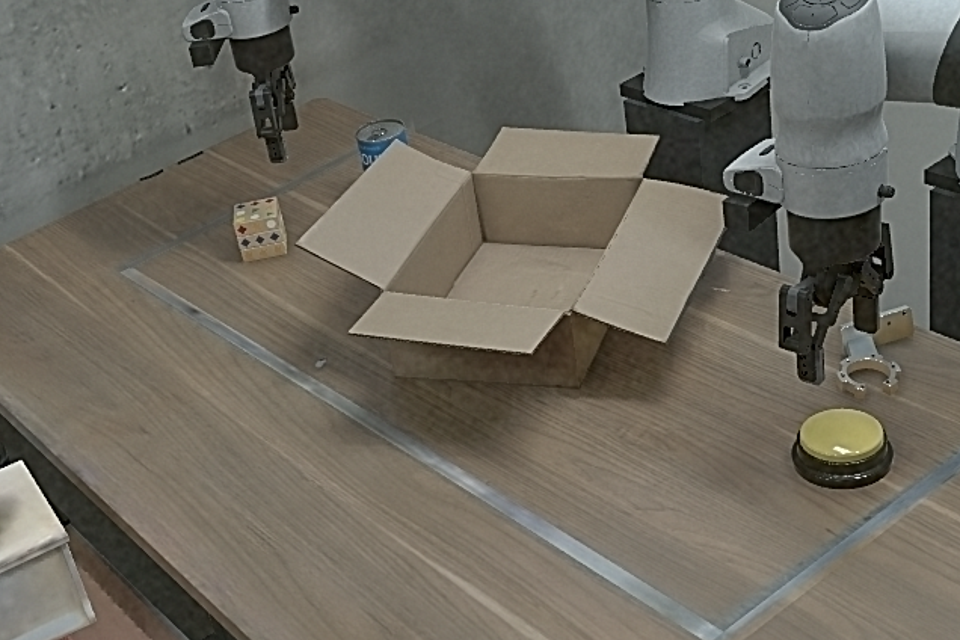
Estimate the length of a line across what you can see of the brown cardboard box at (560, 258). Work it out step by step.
Physical size ≈ 43.4 cm
Opposite edges: (294, 244), (707, 267)
Size in the image = √((707 − 294)² + (267 − 244)²) = 414 px
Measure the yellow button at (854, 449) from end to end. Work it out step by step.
Physical size ≈ 8.8 cm
Opposite edges: (791, 449), (893, 449)
Size in the image = 893 − 791 = 102 px
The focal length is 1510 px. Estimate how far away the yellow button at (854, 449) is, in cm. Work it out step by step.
Distance = focal length × physical size / size in the image = 1510 × 8.8 / 102 = 130.3 cm
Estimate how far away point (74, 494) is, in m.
2.38
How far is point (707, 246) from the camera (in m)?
1.60
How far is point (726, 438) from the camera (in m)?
1.44
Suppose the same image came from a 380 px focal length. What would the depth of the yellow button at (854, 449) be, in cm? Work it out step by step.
Distance = focal length × physical size / size in the image = 380 × 8.8 / 102 = 32.8 cm
